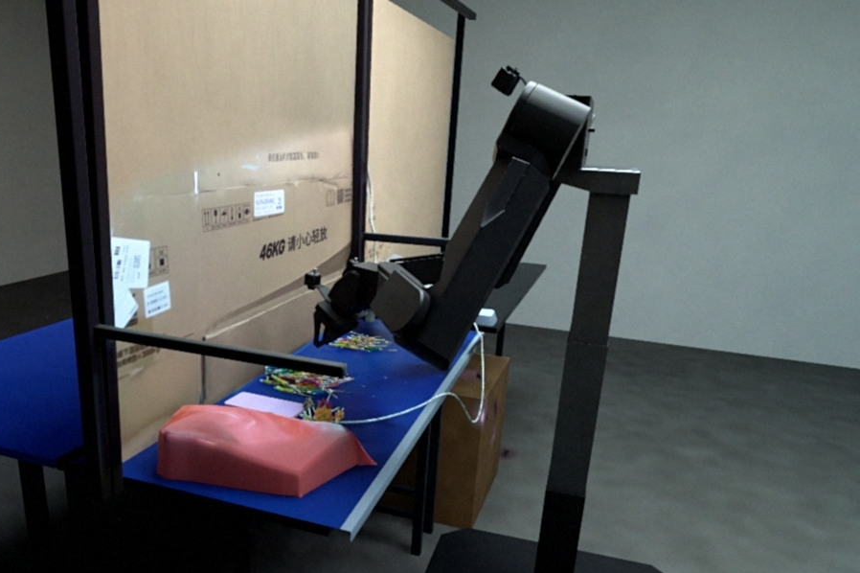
Operator: Could you tell me how long the red plastic bag seen at (x=206, y=444) is in the real world?
Robot: ~12.5 in.
Operator: What is the depth value of the red plastic bag seen at (x=206, y=444)?
Robot: ~42.6 in.
